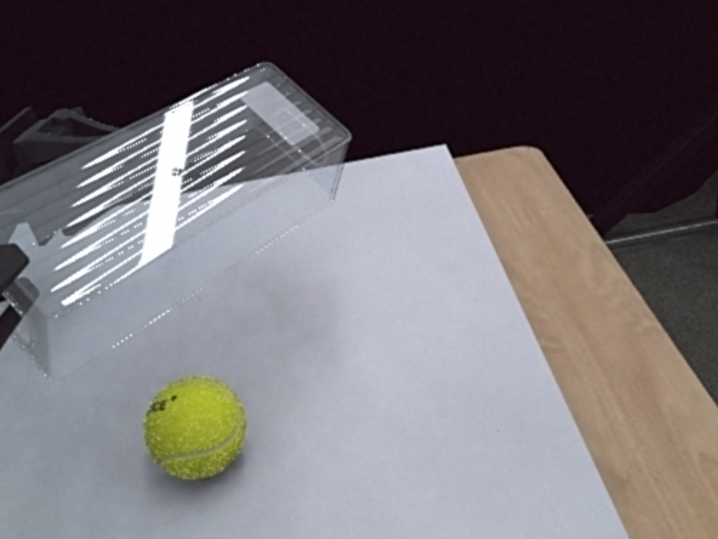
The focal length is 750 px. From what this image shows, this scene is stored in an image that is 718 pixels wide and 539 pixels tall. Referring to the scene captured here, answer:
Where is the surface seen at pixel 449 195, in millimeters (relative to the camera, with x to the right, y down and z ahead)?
(92, -75, 752)

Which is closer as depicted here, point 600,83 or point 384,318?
point 384,318

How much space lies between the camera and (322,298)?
0.65m

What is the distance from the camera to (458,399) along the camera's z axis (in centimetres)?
52.7

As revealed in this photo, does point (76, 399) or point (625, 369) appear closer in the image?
point (625, 369)

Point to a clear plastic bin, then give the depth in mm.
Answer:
[123, 250], 433 mm

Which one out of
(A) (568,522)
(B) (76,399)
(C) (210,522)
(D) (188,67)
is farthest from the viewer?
(D) (188,67)

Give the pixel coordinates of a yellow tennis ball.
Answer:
(208, 423)

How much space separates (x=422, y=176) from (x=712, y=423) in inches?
15.45

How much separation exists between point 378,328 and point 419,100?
1.23 meters

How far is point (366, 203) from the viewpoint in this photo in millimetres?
764

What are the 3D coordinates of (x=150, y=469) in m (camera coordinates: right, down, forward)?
(-0.144, 0.138, 0.518)

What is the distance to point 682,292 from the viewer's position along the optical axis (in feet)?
5.22

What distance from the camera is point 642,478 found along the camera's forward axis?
1.554 feet

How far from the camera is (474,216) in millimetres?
713

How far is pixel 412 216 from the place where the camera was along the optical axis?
0.73 m

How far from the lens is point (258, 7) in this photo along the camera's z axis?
1.72 metres

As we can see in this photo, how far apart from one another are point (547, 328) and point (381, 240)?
0.18m

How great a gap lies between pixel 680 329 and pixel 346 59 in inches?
36.93
